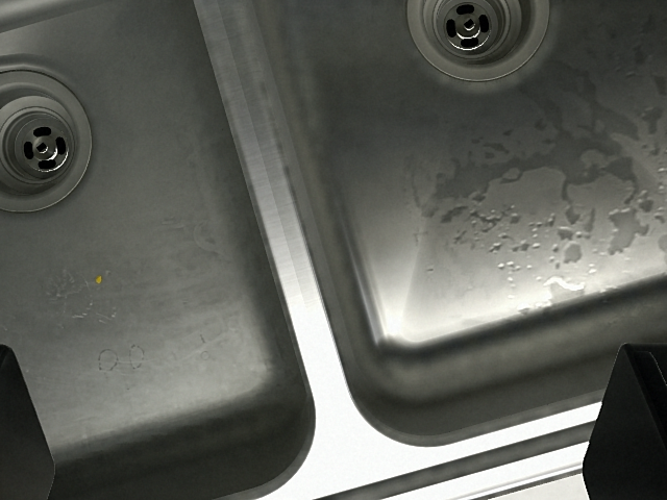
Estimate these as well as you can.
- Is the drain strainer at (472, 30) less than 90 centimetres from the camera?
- yep
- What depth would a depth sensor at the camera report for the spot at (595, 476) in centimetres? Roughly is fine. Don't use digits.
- eight centimetres
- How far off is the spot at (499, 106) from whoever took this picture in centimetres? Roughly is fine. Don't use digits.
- sixty-two centimetres
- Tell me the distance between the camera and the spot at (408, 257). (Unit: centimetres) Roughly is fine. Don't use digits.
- sixty-two centimetres
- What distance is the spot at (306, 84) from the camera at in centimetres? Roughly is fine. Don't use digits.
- sixty-one centimetres
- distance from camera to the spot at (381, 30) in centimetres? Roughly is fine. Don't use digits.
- sixty-one centimetres
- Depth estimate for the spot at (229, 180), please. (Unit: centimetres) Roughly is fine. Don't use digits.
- sixty-one centimetres
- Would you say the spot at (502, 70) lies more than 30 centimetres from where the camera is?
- yep
